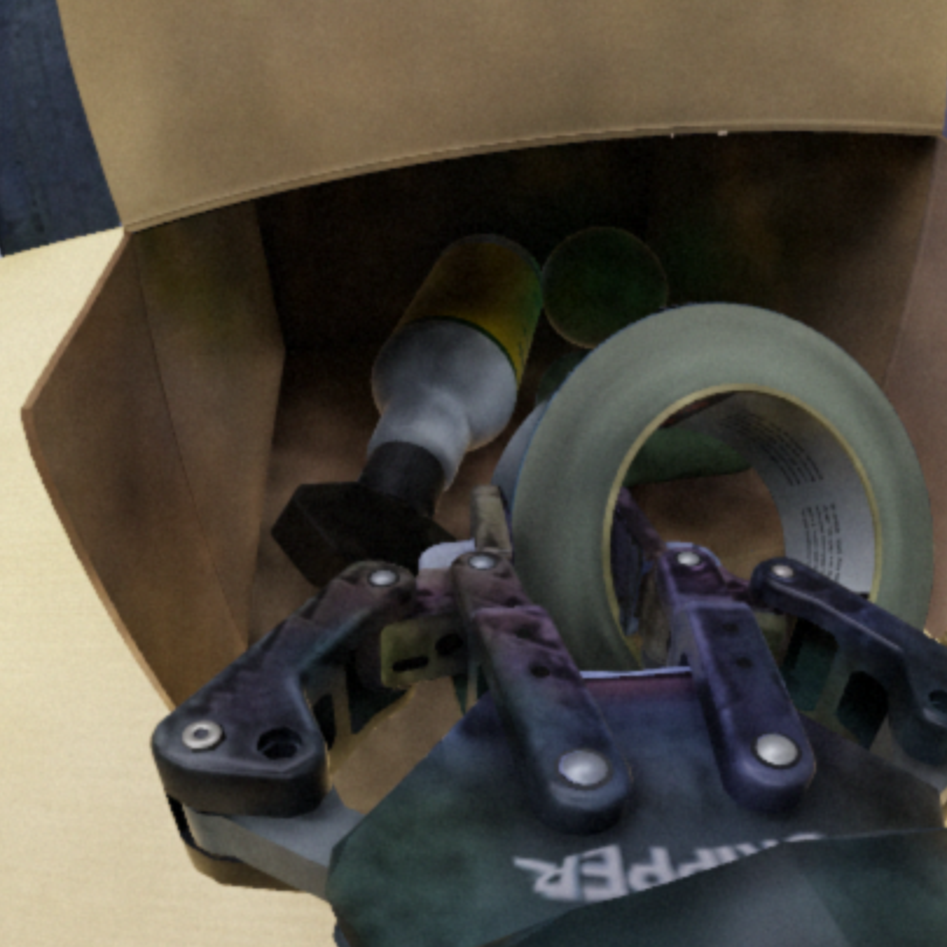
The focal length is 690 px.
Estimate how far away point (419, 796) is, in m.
0.079
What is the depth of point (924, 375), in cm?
19.0
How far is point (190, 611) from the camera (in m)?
0.179
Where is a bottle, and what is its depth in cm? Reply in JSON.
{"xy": [457, 408], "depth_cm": 27.3}
